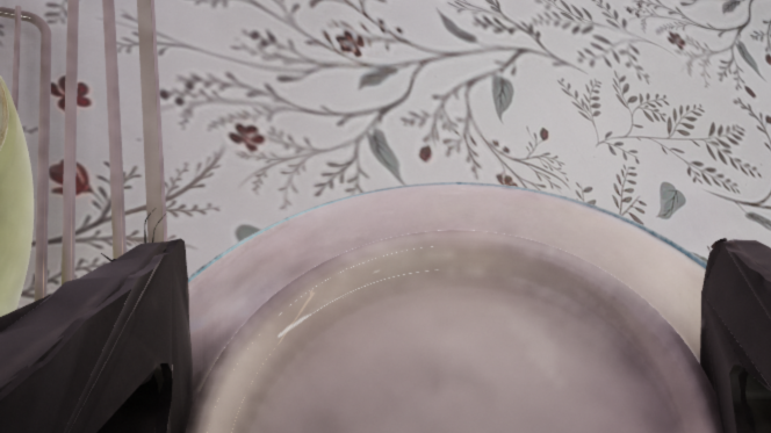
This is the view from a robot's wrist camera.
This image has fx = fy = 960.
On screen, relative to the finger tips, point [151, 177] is higher.
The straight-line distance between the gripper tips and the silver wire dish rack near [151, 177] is 17.8 centimetres.
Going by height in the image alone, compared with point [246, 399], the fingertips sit higher.
